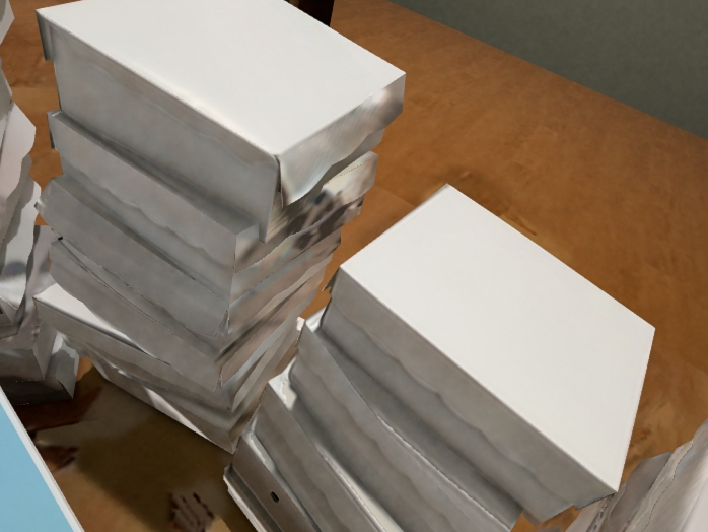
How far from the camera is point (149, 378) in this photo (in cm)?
43.5

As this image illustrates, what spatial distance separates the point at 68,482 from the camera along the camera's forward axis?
442 mm

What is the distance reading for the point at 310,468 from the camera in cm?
33.8

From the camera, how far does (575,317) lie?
0.945ft

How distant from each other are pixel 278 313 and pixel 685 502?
1.047 ft

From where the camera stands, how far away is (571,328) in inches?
11.04

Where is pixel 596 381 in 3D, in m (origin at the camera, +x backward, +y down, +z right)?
(-0.256, 0.072, 0.153)

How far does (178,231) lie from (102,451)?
33.8 centimetres

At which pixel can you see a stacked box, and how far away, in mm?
(68,214), 332 mm

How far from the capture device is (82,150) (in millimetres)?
307

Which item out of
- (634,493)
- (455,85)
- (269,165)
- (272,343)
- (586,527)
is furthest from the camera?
(455,85)

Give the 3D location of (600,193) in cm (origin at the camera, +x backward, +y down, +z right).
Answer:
(-128.4, -23.0, 78.0)

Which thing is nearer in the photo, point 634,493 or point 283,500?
point 634,493

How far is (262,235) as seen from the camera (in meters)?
0.279

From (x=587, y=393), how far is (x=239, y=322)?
249mm

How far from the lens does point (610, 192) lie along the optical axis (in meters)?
1.307

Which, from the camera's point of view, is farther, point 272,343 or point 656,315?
point 656,315

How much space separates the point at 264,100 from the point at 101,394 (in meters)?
0.450
